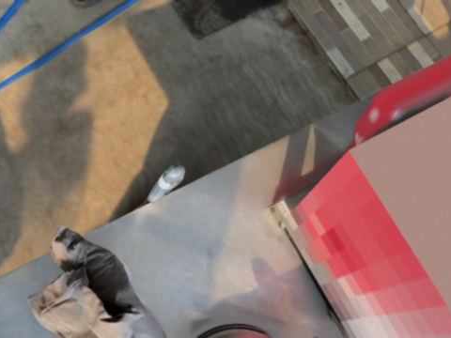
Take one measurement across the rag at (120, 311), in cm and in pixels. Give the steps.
Real size: about 19.1 cm
Edge pixels: (55, 279), (165, 333)
Apparent size = sqrt((165 - 55)^2 + (333 - 279)^2) = 123 px
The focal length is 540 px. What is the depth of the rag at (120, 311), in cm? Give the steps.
Distance = focal length * real size / apparent size = 540 * 19.1 / 123 = 83.9 cm
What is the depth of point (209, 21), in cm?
202.5
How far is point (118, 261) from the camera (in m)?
0.841
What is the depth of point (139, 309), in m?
0.790
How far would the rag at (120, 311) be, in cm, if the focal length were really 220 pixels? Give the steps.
Distance = focal length * real size / apparent size = 220 * 19.1 / 123 = 34.2 cm
